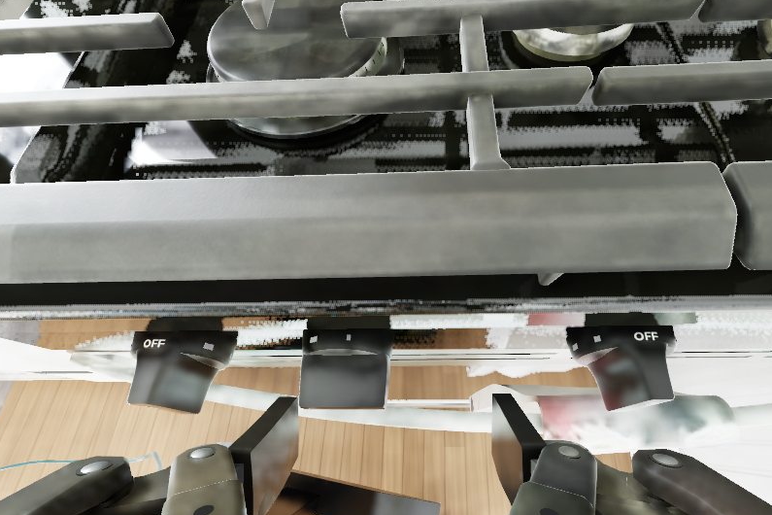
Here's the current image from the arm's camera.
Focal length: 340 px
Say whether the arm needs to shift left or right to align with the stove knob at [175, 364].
Left.
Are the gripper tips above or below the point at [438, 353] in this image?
Below.
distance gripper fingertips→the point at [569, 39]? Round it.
Approximately 23 cm.
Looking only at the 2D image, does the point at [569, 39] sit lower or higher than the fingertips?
Higher.
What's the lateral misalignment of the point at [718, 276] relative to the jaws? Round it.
Right 13 cm.
